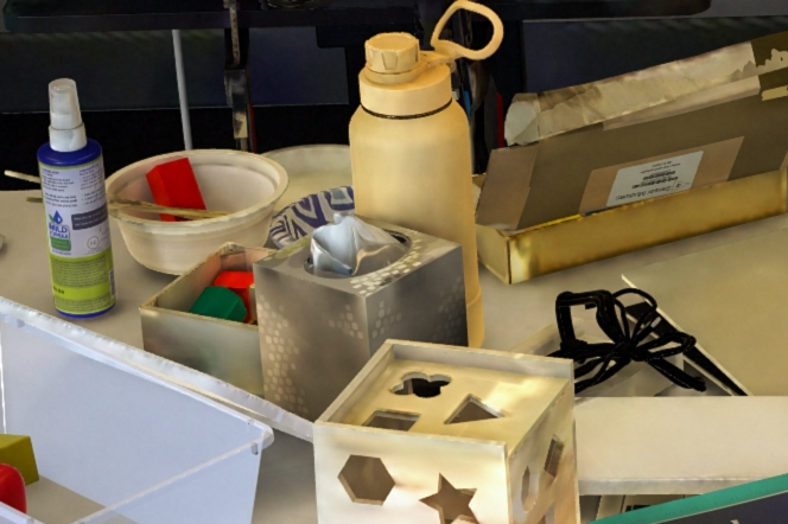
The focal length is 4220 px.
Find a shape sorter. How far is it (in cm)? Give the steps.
Position in the image: (509, 394)
Edges: (361, 398), (541, 420)
Span in the image = sqrt((541 - 361)**2 + (420 - 398)**2) = 181 px
Actual span ~ 13.1 cm
Depth = focal length * actual span / span in the image = 4220 * 13.1 / 181 = 305.4 cm
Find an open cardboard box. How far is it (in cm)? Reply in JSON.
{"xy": [637, 135], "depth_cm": 331.0}
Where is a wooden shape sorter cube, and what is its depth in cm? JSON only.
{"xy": [387, 504], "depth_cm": 285.2}
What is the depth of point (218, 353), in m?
3.20
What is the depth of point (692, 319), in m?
3.22
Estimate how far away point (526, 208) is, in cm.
332.7
